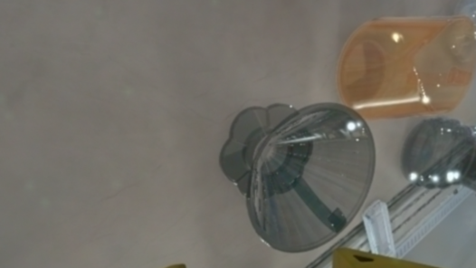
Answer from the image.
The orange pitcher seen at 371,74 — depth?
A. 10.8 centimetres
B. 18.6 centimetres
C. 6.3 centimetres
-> B
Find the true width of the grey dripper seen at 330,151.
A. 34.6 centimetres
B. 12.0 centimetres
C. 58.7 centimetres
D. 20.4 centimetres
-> B
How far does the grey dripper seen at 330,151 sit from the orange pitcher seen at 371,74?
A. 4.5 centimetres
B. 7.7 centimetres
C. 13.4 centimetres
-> B
